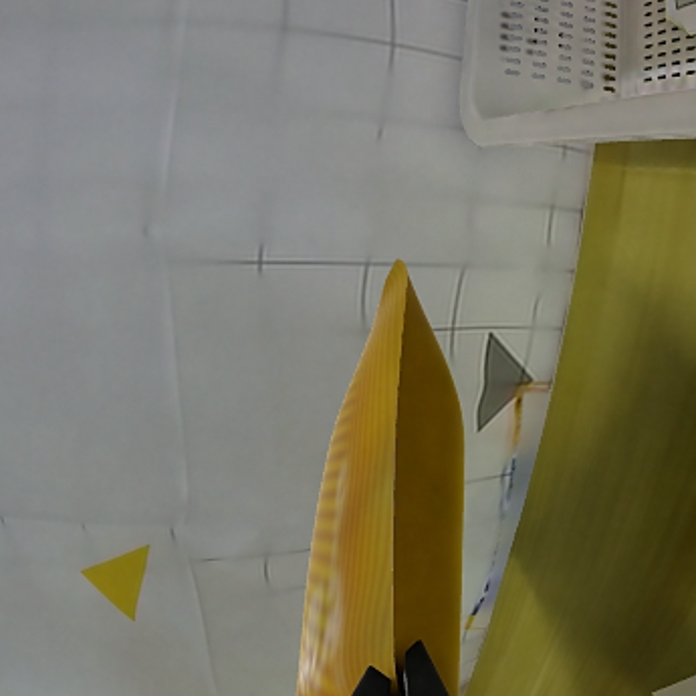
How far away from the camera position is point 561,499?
365mm

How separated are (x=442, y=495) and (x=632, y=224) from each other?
23.3 cm

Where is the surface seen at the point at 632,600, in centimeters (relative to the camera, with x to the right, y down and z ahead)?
(18.2, 17.5, 28.3)

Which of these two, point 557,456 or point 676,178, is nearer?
point 676,178

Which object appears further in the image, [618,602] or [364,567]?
[618,602]

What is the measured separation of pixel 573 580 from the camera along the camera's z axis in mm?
346

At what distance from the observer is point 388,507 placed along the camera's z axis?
5.13 inches

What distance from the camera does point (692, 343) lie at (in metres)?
0.242

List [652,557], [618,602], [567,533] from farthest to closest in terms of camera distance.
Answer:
[567,533]
[618,602]
[652,557]

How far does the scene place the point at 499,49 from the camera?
0.254 metres

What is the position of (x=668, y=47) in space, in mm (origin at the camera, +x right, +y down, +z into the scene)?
(184, -173, 224)

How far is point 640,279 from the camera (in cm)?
28.0

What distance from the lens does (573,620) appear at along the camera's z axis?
343 millimetres

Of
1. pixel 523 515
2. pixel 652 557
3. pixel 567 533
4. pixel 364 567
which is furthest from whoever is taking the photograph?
pixel 523 515

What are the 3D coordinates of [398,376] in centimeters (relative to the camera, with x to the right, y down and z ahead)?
(1.6, 0.9, 16.8)

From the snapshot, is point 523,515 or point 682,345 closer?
point 682,345

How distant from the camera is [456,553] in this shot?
14.4 cm

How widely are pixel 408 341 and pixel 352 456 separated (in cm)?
4.7

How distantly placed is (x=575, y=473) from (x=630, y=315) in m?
0.127

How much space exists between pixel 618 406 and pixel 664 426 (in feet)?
0.141

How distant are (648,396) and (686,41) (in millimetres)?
215

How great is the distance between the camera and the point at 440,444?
16.3cm

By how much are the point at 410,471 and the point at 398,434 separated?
12 millimetres
